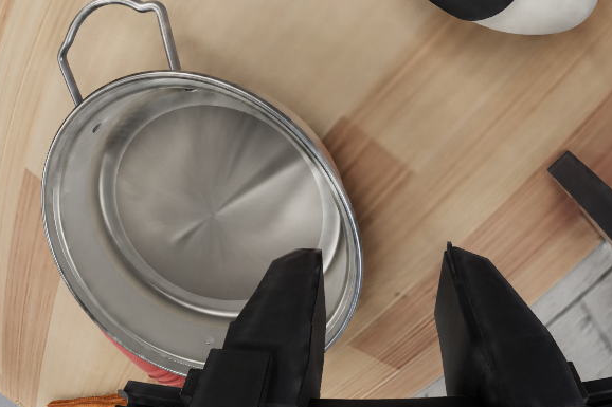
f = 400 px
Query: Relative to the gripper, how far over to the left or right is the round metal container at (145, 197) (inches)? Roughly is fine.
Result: Left: 3 inches.
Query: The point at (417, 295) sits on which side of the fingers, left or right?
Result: Right.
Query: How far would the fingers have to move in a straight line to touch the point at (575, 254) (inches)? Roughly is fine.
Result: Approximately 4 inches.
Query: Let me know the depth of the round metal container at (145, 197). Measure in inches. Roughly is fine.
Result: Approximately 5 inches.
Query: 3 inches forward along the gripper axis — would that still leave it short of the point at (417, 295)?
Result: No.
